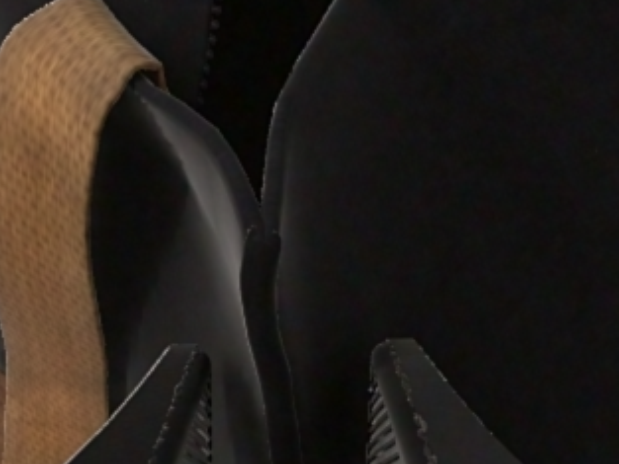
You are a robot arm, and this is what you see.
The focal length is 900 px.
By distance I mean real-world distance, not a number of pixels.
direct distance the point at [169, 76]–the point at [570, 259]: 7.1 centimeters
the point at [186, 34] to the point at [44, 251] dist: 4.0 centimeters
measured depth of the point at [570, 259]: 14.8 centimeters
